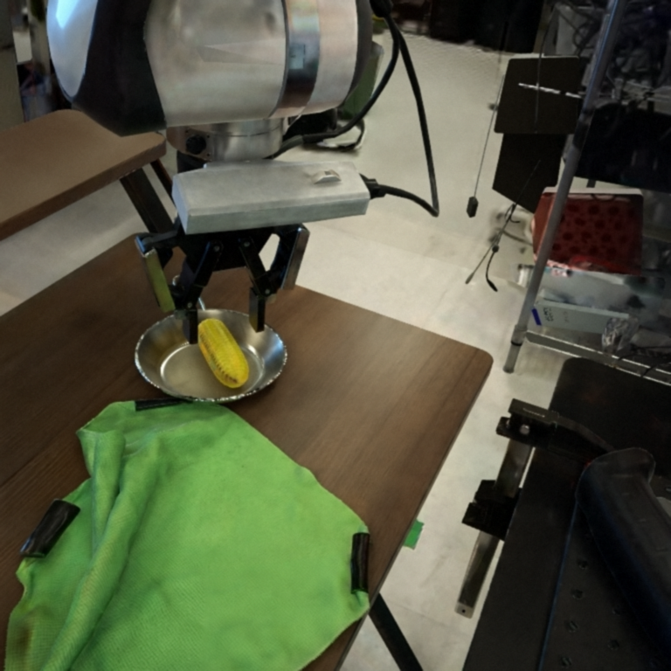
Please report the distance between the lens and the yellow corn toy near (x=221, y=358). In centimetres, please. 66.3
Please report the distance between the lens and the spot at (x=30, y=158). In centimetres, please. 73.0
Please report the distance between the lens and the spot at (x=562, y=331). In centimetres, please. 210.0
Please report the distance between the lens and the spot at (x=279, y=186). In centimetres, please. 50.5
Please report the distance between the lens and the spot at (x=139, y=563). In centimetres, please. 51.6
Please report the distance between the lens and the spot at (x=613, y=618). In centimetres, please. 45.7
